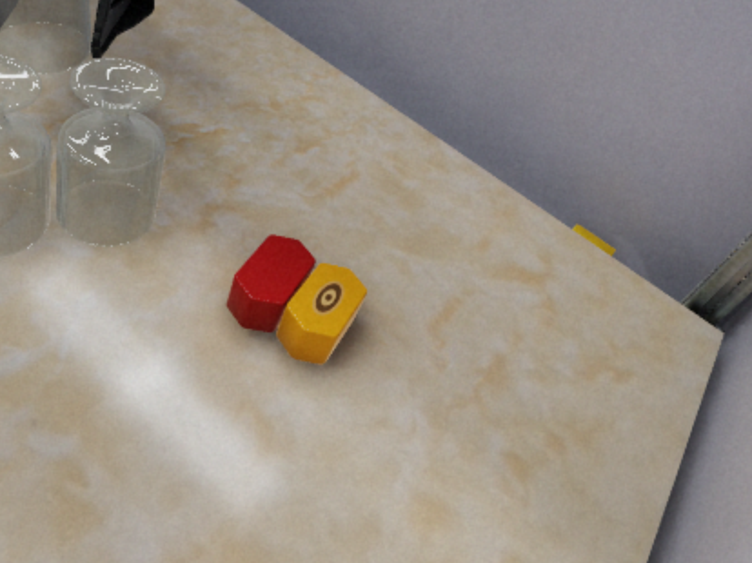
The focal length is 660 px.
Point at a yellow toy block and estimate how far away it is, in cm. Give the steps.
Pixel: (306, 311)
Edge pixels: (290, 356), (349, 268)
Size in the image = sqrt((349 - 290)**2 + (356 - 268)**2) = 106 px
Real size ~ 7.2 cm
Depth = focal length * real size / size in the image = 660 * 7.2 / 106 = 44.8 cm
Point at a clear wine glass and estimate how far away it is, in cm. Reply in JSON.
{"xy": [29, 13], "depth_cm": 41.4}
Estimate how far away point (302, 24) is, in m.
0.816
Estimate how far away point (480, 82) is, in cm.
70.3
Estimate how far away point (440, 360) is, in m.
0.464
